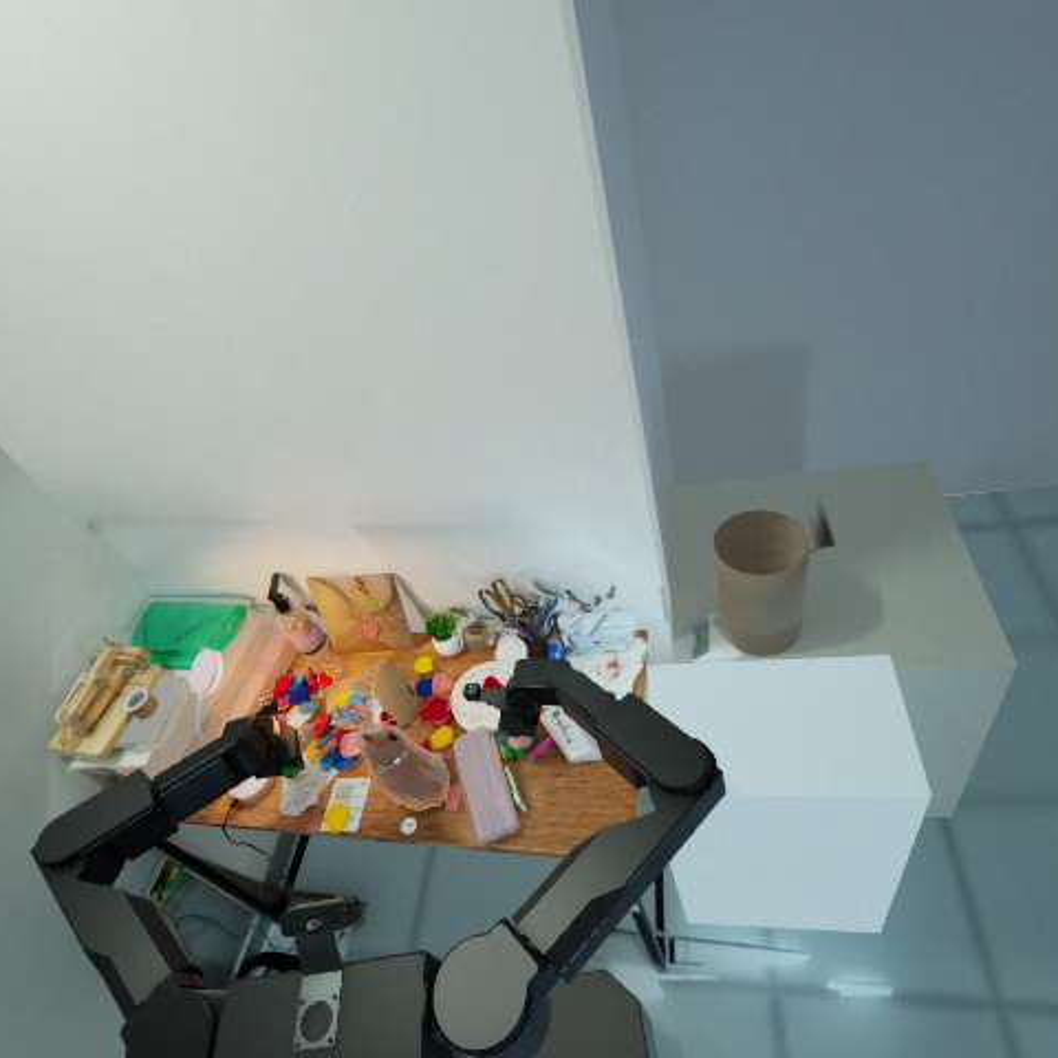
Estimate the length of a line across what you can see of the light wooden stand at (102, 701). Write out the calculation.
Real size ~ 12.8 cm
Endpoints: (75, 685), (132, 720)
Size in pixels = sqrt((132 - 75)**2 + (720 - 685)**2) = 67 px
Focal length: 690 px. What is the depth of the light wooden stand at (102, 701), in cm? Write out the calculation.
Distance = focal length * real size / size in pixels = 690 * 12.8 / 67 = 131.8 cm
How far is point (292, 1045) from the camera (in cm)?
80.3
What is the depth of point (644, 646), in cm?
138.7
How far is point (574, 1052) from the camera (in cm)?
138.2
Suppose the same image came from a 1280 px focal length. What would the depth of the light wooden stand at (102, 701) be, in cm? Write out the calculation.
Distance = focal length * real size / size in pixels = 1280 * 12.8 / 67 = 244.5 cm
